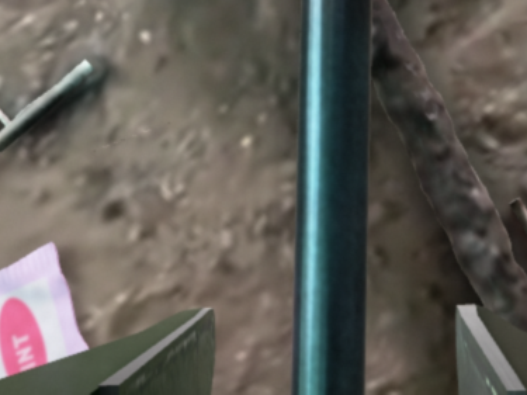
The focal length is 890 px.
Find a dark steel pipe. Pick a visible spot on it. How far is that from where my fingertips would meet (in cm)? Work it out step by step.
Where the fingertips would meet: pixel (339, 366), depth ≈ 19.0 cm
Dark steel pipe: pixel (332, 79), depth ≈ 22.2 cm
Ahead = object depth - fingertip depth = 22.2 - 19.0 = 3.2 cm
Right of the fingertips ≈ -0.3 cm
Down from the fingertips ≈ -6.4 cm
Distance = √(ahead² + right² + down²) = √(3.2² + (-0.3)² + (-6.4)²) = 7.2 cm
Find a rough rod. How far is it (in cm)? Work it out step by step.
Position in the image: (411, 93)
Edge pixels: (420, 185), (467, 161)
Apparent size = √((467 - 420)² + (185 - 161)²) = 53 px
Physical size ≈ 1.5 cm
Distance from the camera = focal length · physical size / apparent size = 890 · 1.5 / 53 = 25.2 cm
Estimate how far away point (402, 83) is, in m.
0.24
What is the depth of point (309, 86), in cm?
22.4
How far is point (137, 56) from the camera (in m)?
0.26
